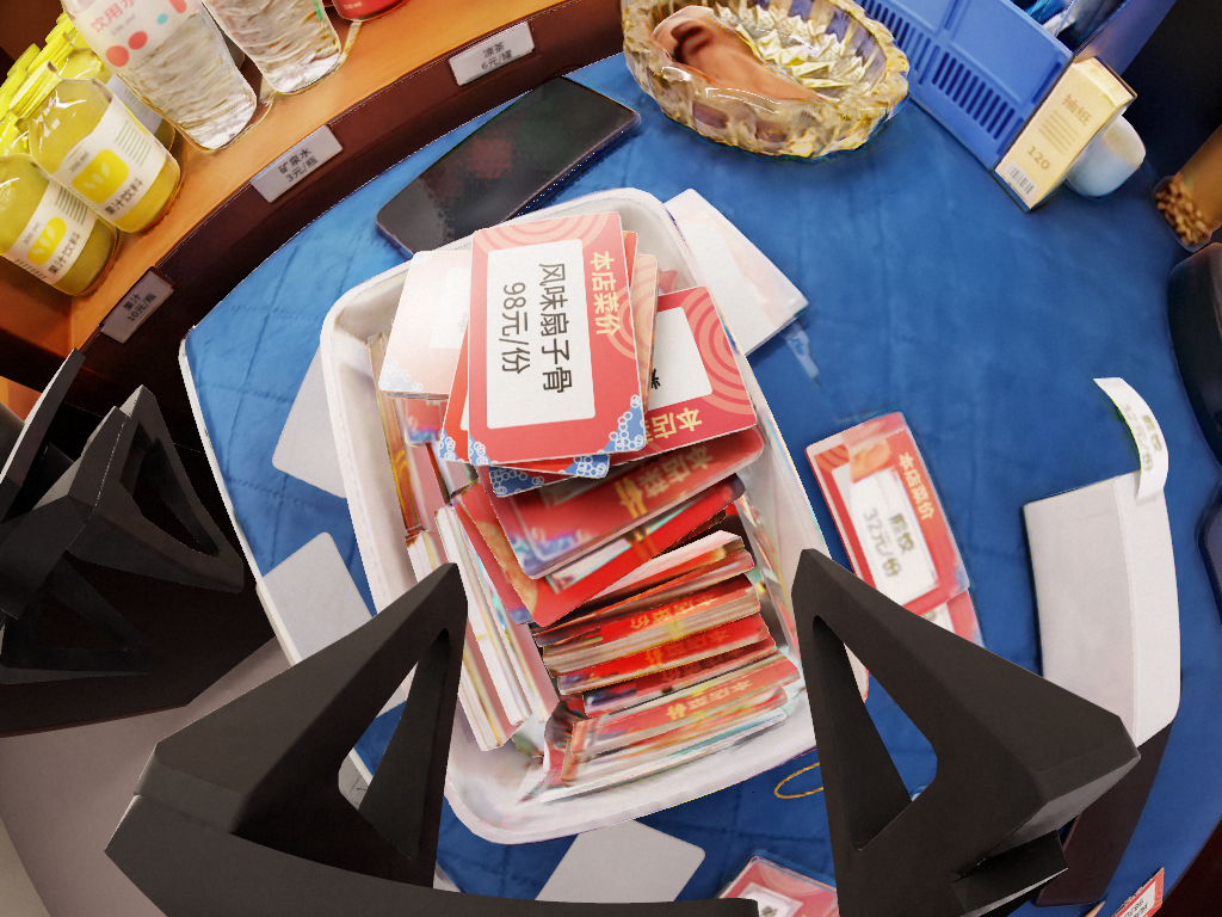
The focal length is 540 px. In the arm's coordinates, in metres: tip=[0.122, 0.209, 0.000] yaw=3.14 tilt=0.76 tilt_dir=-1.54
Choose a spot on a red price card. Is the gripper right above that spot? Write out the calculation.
Red price card: at (556, 291)
Going straight down, the gripper lands at: (632, 578)
Error right in the image ≈ -0.022 m
Error up in the image ≈ 0.093 m
Image right, in the arm's axes = (cos(yaw), sin(yaw)) = (cos(3.14), sin(3.14)) = (-1.000, 0.002)
Image up, in the arm's axes = (-sin(yaw), cos(yaw)) = (-0.002, -1.000)
Move = error right × image right + error up × image up = -0.022 × (-1.000, 0.002) + 0.093 × (-0.002, -1.000) = (0.022, -0.093) m
Goal = tip + move = (0.122, 0.209) + (0.022, -0.093) = (0.144, 0.116) m
Distance to move = √(0.022² + (-0.093)²) = 0.096 m
Lined up (within 0.02 m)? 0.096 ≥ 0.02, so no
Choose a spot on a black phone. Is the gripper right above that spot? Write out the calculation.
Black phone: at (493, 159)
Going straight down, the gripper lands at: (632, 578)
Error right in the image ≈ -0.078 m
Error up in the image ≈ 0.242 m
Image right, in the arm's axes = (cos(yaw), sin(yaw)) = (cos(3.14), sin(3.14)) = (-1.000, 0.002)
Image up, in the arm's axes = (-sin(yaw), cos(yaw)) = (-0.002, -1.000)
Move = error right × image right + error up × image up = -0.078 × (-1.000, 0.002) + 0.242 × (-0.002, -1.000) = (0.078, -0.242) m
Goal = tip + move = (0.122, 0.209) + (0.078, -0.242) = (0.200, -0.033) m
Distance to move = √(0.078² + (-0.242)²) = 0.254 m
Lined up (within 0.02 m)? 0.254 ≥ 0.02, so no
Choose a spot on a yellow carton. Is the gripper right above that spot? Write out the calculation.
Yellow carton: at (1050, 133)
Going straight down, the gripper lands at: (632, 578)
Error right in the image ≈ 0.282 m
Error up in the image ≈ 0.250 m
Image right, in the arm's axes = (cos(yaw), sin(yaw)) = (cos(3.14), sin(3.14)) = (-1.000, 0.002)
Image up, in the arm's axes = (-sin(yaw), cos(yaw)) = (-0.002, -1.000)
Move = error right × image right + error up × image up = 0.282 × (-1.000, 0.002) + 0.250 × (-0.002, -1.000) = (-0.282, -0.249) m
Goal = tip + move = (0.122, 0.209) + (-0.282, -0.249) = (-0.160, -0.040) m
Distance to move = √((-0.282)² + (-0.249)²) = 0.376 m
Lined up (within 0.02 m)? 0.376 ≥ 0.02, so no
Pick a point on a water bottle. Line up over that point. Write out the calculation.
Water bottle: at (158, 66)
Going straight down, the gripper lands at: (632, 578)
Error right in the image ≈ -0.270 m
Error up in the image ≈ 0.273 m
Image right, in the arm's axes = (cos(yaw), sin(yaw)) = (cos(3.14), sin(3.14)) = (-1.000, 0.002)
Image up, in the arm's axes = (-sin(yaw), cos(yaw)) = (-0.002, -1.000)
Move = error right × image right + error up × image up = -0.270 × (-1.000, 0.002) + 0.273 × (-0.002, -1.000) = (0.269, -0.274) m
Goal = tip + move = (0.122, 0.209) + (0.269, -0.274) = (0.391, -0.065) m
Distance to move = √(0.269² + (-0.274)²) = 0.384 m
Already lined up (within 0.02 m)? 0.384 ≥ 0.02, so no
